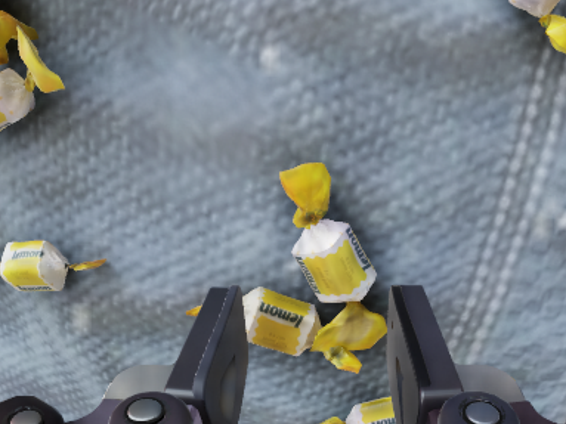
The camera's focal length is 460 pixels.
<question>Tell me the distance from the viewpoint to the surface at column 549, row 373. No need to be exact.</question>
<answer>6 inches</answer>
<question>Work out how far the surface at column 207, row 214 is from the camera's viewpoint. No need to be exact.</question>
<answer>5 inches</answer>
<question>If I'm looking through this camera, how far away is the surface at column 534, row 337? No need to be exact.</question>
<answer>5 inches</answer>
<question>I need to know: is the surface at column 287, row 411 nearer the camera than the surface at column 58, row 265 is? Answer yes or no.</question>
<answer>No</answer>
